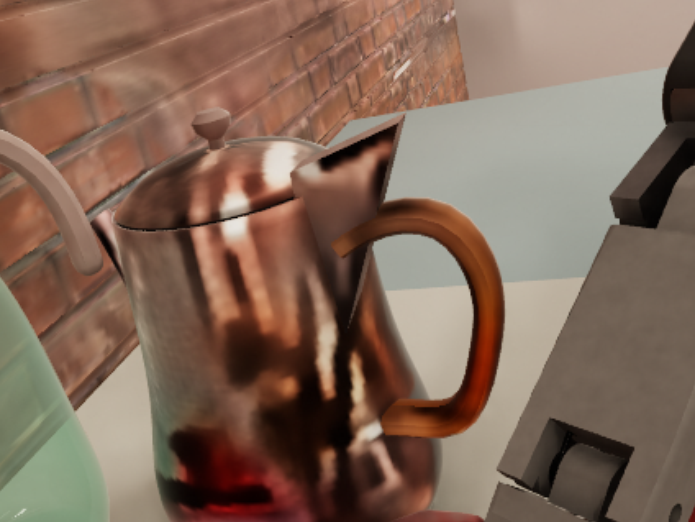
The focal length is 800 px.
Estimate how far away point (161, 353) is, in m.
0.384
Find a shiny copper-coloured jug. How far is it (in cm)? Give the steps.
Pixel: (227, 302)
Edges: (146, 374), (503, 283)
Size in pixels = √((503 − 146)² + (374 − 283)²) = 368 px
Real size ≈ 17.4 cm
Depth = focal length × real size / size in pixels = 800 × 17.4 / 368 = 37.8 cm
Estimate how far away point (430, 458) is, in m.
0.403
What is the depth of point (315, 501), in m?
0.371
